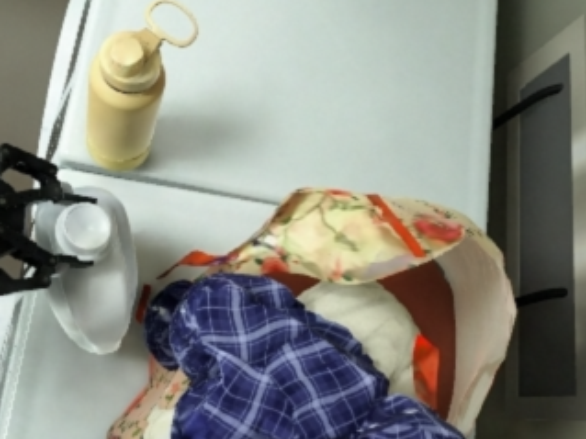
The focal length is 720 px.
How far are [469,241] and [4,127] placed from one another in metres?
1.61

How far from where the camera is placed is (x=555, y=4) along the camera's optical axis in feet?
4.42

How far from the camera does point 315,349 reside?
2.581 ft

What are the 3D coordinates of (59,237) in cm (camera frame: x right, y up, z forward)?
(-22.1, -1.8, 66.3)

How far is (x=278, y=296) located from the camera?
2.733 ft

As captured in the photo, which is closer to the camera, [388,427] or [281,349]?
[388,427]

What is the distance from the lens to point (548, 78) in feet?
4.36

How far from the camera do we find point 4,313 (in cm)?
125.7

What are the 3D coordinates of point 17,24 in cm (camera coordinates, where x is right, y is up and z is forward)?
(-87.4, 61.8, 220.3)

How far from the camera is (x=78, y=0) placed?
1432mm

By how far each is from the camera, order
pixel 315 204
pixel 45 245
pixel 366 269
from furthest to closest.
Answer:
pixel 315 204 > pixel 366 269 > pixel 45 245

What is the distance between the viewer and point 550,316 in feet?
3.96

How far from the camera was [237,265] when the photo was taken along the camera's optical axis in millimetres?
857

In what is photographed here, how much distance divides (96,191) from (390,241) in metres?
0.32

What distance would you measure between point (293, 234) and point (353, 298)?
0.406 ft

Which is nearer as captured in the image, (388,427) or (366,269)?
(388,427)

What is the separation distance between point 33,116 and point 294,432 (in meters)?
1.70
